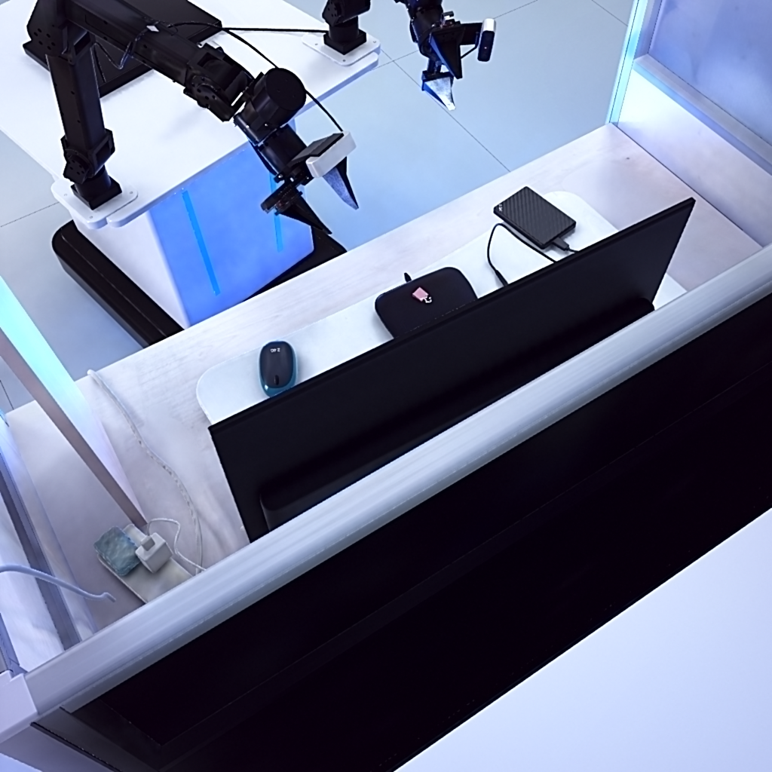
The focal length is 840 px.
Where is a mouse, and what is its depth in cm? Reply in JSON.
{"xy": [274, 374], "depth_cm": 120.6}
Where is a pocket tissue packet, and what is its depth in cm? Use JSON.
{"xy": [124, 551], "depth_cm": 109.6}
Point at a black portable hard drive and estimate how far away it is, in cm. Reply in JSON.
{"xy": [543, 215], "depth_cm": 138.6}
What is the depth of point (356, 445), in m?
0.86
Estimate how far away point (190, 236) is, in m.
1.86
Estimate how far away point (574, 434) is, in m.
0.88
